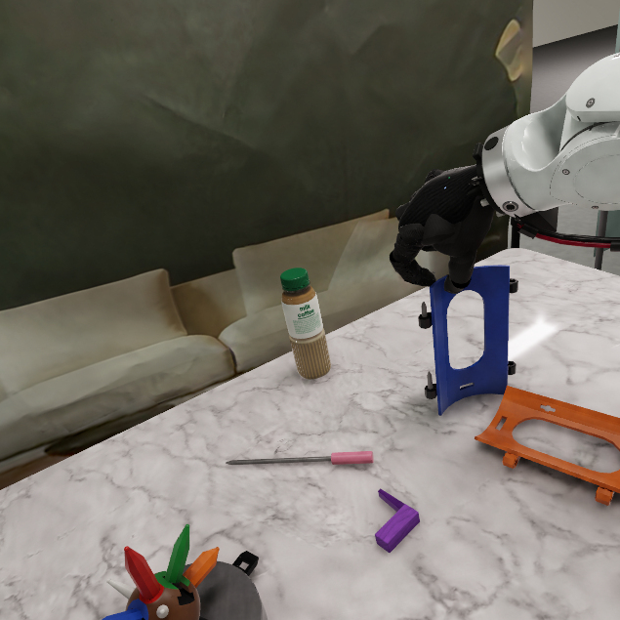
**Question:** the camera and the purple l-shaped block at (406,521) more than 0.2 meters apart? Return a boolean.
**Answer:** true

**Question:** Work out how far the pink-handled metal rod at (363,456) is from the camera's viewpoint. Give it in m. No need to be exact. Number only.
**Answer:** 0.59

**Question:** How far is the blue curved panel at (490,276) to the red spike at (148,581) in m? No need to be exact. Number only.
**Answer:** 0.46

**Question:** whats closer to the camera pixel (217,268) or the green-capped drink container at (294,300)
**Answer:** green-capped drink container at (294,300)

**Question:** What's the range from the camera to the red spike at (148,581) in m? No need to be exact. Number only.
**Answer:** 0.38

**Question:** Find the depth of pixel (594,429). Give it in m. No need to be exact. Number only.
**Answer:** 0.56

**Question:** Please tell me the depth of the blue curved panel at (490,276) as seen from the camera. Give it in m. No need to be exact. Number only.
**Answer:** 0.58

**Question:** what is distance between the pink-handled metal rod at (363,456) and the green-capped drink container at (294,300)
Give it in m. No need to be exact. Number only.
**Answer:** 0.23

